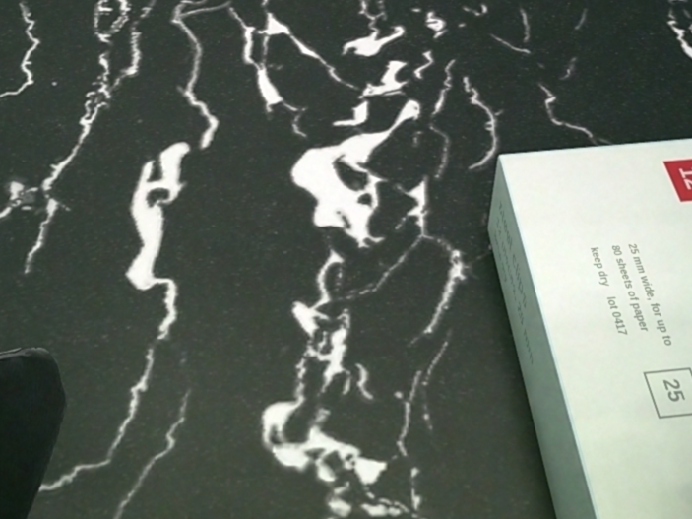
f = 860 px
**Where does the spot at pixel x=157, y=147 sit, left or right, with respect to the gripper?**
The spot at pixel x=157, y=147 lies to the gripper's left.

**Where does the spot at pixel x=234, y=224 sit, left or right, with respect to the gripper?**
The spot at pixel x=234, y=224 lies to the gripper's left.

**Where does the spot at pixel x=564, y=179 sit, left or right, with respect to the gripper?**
The spot at pixel x=564, y=179 lies to the gripper's right.

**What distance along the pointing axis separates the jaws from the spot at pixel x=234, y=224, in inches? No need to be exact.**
In the pointing direction, the distance still to close between the jaws and the spot at pixel x=234, y=224 is 4 inches.

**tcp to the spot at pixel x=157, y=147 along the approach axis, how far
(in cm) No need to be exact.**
Along the tool axis, the spot at pixel x=157, y=147 sits beyond the tool tip by 13 centimetres.

